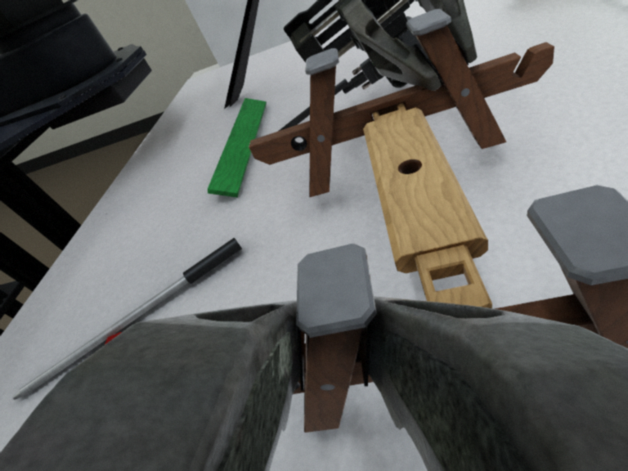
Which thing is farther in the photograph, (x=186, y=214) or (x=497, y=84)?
(x=186, y=214)

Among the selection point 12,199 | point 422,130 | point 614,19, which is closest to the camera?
point 422,130

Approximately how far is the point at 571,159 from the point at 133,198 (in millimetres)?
412

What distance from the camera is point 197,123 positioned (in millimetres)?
503

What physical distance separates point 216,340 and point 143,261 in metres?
0.295

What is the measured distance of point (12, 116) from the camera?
16.13 inches

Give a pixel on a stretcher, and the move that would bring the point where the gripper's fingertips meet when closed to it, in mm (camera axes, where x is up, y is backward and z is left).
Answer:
(399, 157), offset (68, -71, -39)

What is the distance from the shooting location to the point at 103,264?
329mm

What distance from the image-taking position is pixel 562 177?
8.78 inches

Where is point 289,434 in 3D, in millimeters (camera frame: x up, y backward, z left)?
(-96, -170, 12)

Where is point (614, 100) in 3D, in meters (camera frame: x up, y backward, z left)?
(0.097, -0.255, -0.216)

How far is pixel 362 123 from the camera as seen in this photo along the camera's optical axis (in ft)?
0.761

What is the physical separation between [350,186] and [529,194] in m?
0.125

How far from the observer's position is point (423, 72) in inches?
8.14

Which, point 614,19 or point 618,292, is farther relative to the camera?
point 614,19

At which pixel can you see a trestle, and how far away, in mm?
(471, 95), 216 mm

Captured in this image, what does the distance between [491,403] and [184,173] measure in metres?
0.409

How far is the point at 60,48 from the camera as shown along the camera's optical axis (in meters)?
0.387

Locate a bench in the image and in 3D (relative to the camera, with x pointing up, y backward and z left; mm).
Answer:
(242, 127), at (123, -407, 82)

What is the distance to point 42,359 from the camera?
266 mm

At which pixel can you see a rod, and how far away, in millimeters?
[211, 259], 265 millimeters
